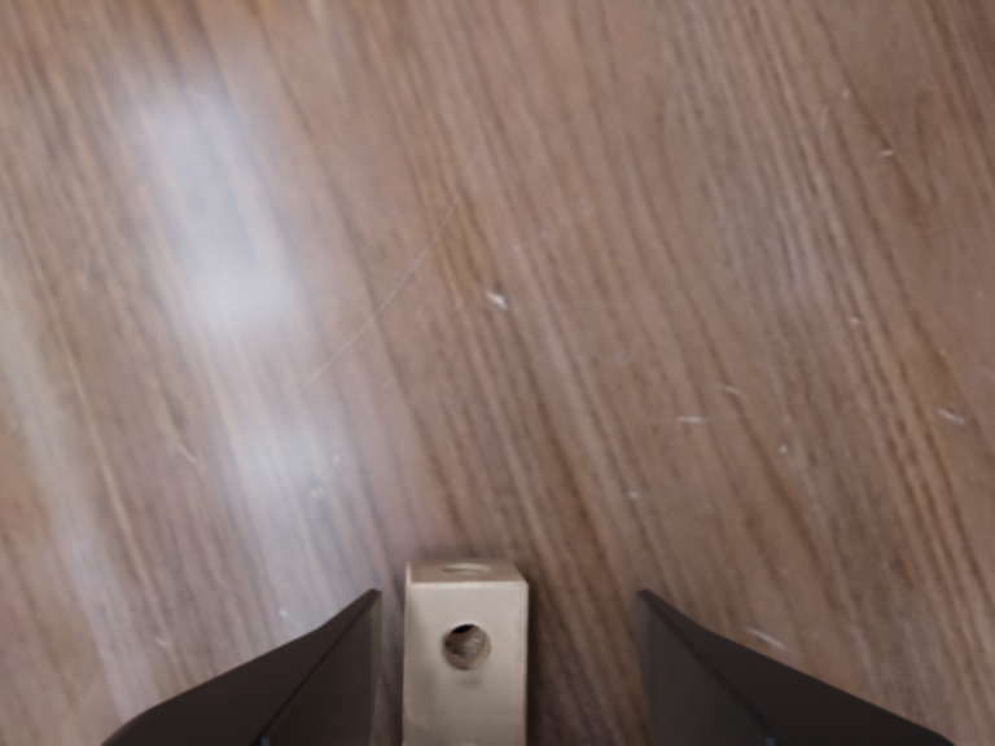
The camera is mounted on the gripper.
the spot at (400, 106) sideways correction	0.03 m to the left
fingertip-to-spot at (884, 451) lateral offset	0.12 m to the right
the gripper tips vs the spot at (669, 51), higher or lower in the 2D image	Lower
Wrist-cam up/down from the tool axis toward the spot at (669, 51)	Up
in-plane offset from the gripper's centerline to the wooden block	0.02 m to the left, 0.02 m down
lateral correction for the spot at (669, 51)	Right
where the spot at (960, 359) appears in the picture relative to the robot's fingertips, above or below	Above
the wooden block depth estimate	0.19 m
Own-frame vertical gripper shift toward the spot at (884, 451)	Up
